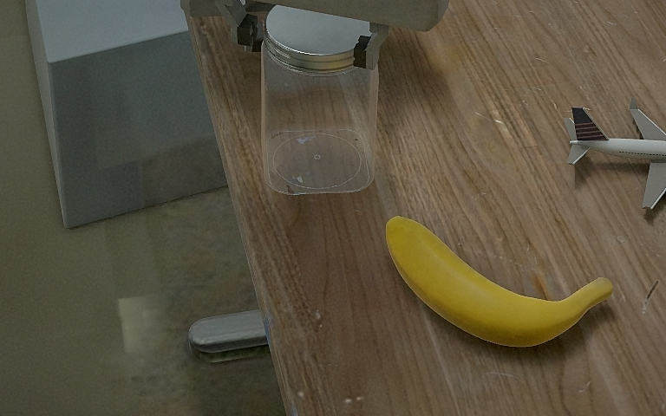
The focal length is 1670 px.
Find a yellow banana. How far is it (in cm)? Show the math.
Position in the image: (426, 251)
Edge pixels: (394, 263), (579, 319)
Size in pixels = sqrt((579 - 394)^2 + (319 - 263)^2) = 193 px
True size: about 13.7 cm
Distance from the camera = focal length * true size / size in pixels = 1670 * 13.7 / 193 = 118.5 cm
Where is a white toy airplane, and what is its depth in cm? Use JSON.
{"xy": [652, 150], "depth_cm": 130.0}
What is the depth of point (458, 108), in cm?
136.8
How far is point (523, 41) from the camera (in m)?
1.445
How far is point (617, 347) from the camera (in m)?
1.162
